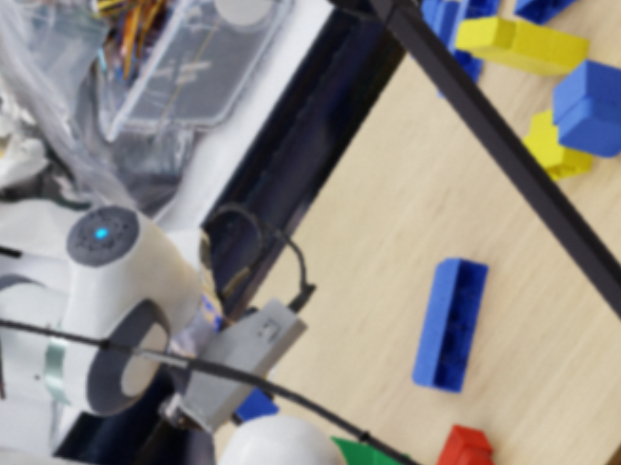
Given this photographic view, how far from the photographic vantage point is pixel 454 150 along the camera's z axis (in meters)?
4.063

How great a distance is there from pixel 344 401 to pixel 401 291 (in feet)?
0.476

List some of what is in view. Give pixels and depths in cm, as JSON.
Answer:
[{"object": "large blue toy brick", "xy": [602, 112], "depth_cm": 365.1}]

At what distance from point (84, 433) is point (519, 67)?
1137 millimetres

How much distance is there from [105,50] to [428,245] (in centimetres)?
67.0

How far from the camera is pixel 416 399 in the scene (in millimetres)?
3999

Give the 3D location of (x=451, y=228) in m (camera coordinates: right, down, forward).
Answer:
(0.139, -0.004, 4.024)

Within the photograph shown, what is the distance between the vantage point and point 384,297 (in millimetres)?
4140

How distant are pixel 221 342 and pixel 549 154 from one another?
353 mm

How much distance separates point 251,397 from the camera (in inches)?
151.78

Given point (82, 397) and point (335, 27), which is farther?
point (335, 27)

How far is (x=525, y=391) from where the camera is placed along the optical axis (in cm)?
376.9

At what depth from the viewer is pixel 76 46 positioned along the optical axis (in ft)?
14.427

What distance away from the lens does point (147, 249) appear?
360.4cm

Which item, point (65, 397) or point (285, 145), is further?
point (285, 145)

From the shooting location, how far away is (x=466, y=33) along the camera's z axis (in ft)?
12.643

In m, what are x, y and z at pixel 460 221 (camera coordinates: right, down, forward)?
(0.148, -0.011, 4.006)

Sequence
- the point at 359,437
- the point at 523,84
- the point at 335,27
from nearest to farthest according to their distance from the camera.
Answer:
the point at 359,437 < the point at 523,84 < the point at 335,27
